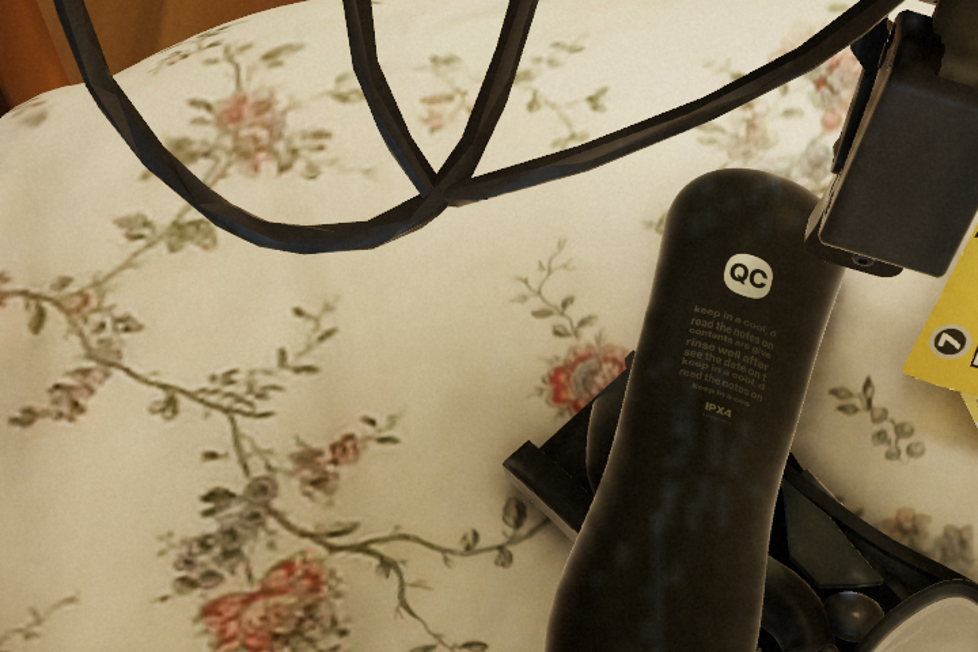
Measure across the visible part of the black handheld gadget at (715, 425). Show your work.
Real span: about 4.6 cm
Edges: (622, 403), (791, 443)
Span in pixels = sqrt((791 - 622)^2 + (443 - 403)^2) = 174 px
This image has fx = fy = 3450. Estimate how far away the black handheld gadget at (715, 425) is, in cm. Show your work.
Distance from the camera = focal length * real span / span in pixels = 3450 * 4.6 / 174 = 91.2 cm
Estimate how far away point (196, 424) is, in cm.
95.9
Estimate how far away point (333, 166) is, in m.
1.010
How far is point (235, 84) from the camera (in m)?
1.043
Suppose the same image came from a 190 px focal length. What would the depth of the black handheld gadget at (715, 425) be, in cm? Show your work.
Distance from the camera = focal length * real span / span in pixels = 190 * 4.6 / 174 = 5.0 cm
